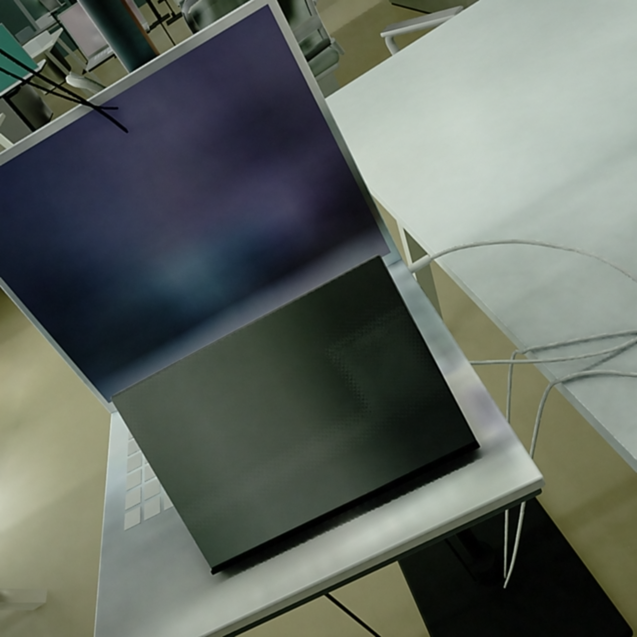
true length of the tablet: 193 millimetres.
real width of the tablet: 136 millimetres.
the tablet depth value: 348 millimetres.
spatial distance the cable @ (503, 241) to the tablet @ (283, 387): 252 millimetres.
